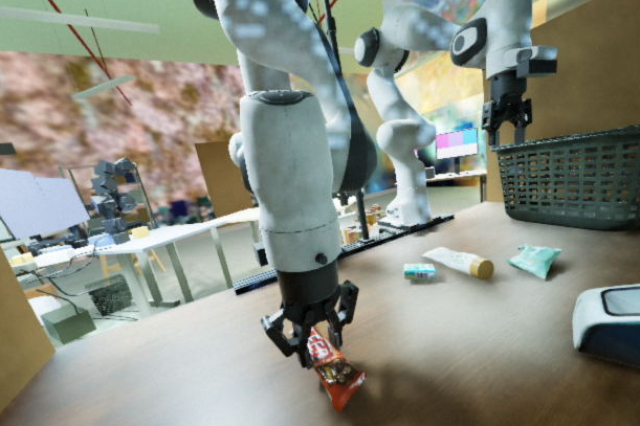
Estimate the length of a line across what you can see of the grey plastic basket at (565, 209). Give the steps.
Actual size ≈ 27.6 cm
Edges: (597, 132), (611, 231)
Apparent size = √((611 - 597)² + (231 - 132)²) = 100 px
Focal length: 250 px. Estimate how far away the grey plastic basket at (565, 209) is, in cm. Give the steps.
Depth = focal length · actual size / apparent size = 250 · 27.6 / 100 = 69.0 cm
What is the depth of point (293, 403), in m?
0.323
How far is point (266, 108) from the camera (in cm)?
20.7
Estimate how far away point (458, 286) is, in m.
0.540
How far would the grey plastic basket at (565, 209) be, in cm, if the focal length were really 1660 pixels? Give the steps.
Depth = focal length · actual size / apparent size = 1660 · 27.6 / 100 = 458.2 cm
